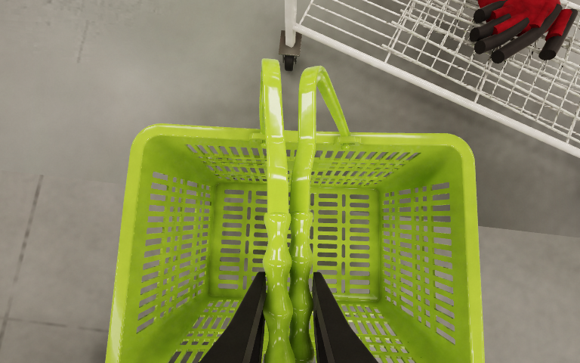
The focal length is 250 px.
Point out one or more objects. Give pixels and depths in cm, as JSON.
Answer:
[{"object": "green basket", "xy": [147, 157], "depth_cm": 26.5}, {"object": "snack rack", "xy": [290, 35], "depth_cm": 46.4}]

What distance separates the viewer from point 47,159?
525 mm

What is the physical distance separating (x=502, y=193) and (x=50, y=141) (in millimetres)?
934

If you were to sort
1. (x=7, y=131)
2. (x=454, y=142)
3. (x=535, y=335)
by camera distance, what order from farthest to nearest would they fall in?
(x=7, y=131)
(x=535, y=335)
(x=454, y=142)

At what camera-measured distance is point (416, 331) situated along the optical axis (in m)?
0.312

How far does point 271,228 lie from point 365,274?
0.448m

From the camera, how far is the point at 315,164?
1.048ft

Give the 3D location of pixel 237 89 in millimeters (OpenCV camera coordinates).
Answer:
(-112, -197, 545)

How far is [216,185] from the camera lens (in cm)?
43.2

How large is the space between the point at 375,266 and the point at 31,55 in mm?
830

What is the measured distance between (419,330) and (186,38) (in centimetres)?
67.6

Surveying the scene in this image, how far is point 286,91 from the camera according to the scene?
54.4 centimetres

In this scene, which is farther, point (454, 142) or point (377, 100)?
point (377, 100)

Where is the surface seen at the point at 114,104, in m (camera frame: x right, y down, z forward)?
(-0.373, -0.163, 0.541)

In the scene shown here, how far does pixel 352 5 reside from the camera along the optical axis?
1.875 feet

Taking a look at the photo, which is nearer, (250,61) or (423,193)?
(423,193)

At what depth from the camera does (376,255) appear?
41.8 centimetres

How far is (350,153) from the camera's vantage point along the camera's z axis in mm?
526
